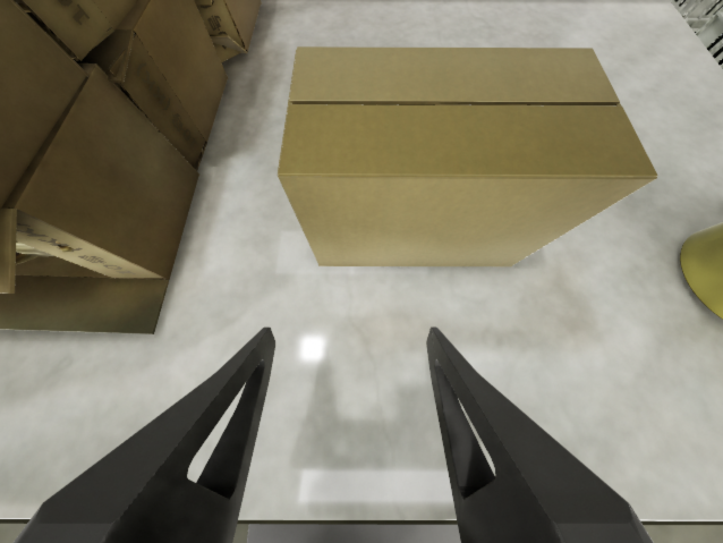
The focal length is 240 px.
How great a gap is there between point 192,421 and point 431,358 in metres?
0.096

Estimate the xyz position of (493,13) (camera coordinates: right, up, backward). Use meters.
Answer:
(0.197, 0.384, -0.357)

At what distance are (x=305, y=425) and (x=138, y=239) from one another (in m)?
0.194

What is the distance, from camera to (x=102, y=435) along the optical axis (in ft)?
0.572

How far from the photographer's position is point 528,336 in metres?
0.199

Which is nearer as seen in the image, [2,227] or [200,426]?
[200,426]

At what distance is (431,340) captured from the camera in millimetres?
117

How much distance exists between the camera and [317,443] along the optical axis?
17.3 cm

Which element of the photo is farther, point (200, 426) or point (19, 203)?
point (19, 203)

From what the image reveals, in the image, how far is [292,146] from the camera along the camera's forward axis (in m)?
0.116

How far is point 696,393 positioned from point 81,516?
347mm

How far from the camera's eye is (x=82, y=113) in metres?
0.158

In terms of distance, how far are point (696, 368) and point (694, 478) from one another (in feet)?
0.261

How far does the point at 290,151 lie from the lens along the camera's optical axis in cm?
11.5

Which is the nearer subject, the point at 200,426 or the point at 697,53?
the point at 200,426

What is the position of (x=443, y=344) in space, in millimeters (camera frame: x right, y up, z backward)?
(35, -32, -102)

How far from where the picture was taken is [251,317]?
0.204m
